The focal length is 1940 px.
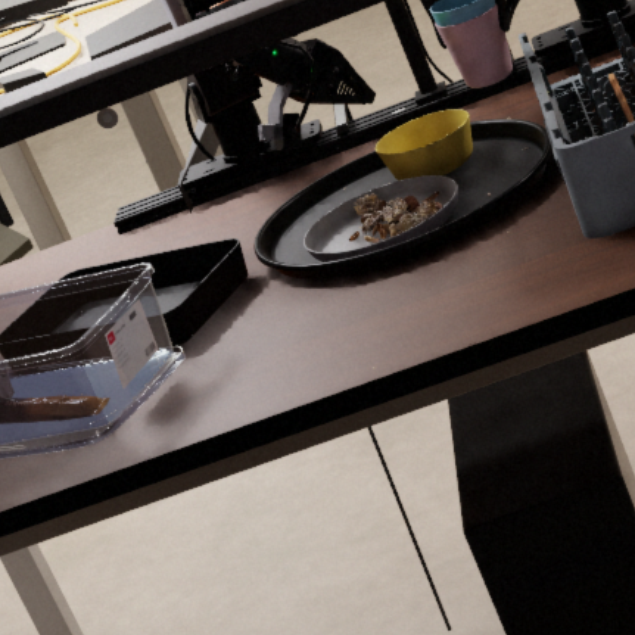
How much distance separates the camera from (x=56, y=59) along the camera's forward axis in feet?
12.55

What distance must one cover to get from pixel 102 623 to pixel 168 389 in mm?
1336

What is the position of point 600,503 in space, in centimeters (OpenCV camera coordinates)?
(31.6, 20.8, 217.8)

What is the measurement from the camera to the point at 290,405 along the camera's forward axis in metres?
1.86

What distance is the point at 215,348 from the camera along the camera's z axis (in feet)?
6.82

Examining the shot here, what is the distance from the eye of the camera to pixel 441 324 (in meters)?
1.90

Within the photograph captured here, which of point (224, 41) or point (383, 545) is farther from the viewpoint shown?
point (383, 545)

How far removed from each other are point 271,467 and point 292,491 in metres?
0.13

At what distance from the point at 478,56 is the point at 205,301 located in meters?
0.42

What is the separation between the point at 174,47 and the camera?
1643 mm

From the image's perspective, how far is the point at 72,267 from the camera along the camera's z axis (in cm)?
253.9

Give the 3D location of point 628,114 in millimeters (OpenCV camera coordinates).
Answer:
(342, -224, 2132)

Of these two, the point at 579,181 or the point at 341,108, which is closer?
the point at 579,181

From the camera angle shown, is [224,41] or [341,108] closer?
[224,41]

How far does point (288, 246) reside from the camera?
2.27 m

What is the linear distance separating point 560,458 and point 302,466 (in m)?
1.30

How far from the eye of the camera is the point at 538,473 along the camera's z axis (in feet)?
7.37
